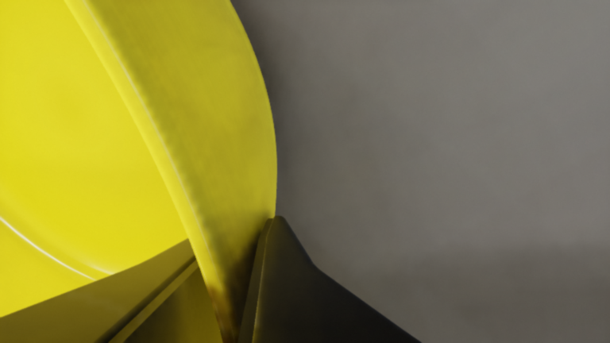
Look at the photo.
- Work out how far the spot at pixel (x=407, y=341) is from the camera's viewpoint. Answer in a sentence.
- Along the camera's viewing axis, the spot at pixel (x=407, y=341) is 37 mm out.
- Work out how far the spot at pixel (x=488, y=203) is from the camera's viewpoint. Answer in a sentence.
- Along the camera's viewing axis, the spot at pixel (x=488, y=203) is 148 mm out.
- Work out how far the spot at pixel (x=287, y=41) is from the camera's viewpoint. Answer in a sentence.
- Along the camera's viewing axis, the spot at pixel (x=287, y=41) is 143 mm out.
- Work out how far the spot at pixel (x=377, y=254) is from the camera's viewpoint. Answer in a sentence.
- Along the camera's viewing axis, the spot at pixel (x=377, y=254) is 165 mm out.
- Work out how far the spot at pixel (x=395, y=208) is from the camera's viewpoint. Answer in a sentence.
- Along the camera's viewing axis, the spot at pixel (x=395, y=208) is 156 mm out.
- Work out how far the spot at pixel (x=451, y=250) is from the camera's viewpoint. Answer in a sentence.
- Along the camera's viewing axis, the spot at pixel (x=451, y=250) is 157 mm out.
